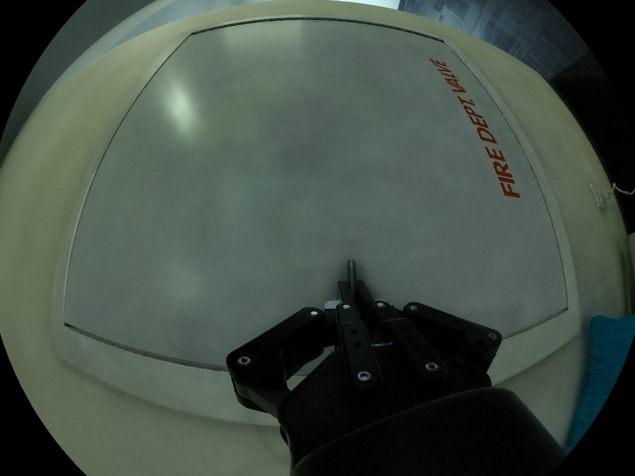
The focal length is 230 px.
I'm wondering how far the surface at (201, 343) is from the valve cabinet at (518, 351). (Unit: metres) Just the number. 0.308
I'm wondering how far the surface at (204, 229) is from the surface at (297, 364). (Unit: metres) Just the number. 0.141
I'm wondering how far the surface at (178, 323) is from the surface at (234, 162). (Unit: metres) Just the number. 0.158
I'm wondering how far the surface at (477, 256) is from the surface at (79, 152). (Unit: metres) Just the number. 0.620
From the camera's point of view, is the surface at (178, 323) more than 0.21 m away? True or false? false
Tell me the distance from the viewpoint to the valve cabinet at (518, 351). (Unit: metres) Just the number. 0.155
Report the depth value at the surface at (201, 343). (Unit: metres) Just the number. 0.152
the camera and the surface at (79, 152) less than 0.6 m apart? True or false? true
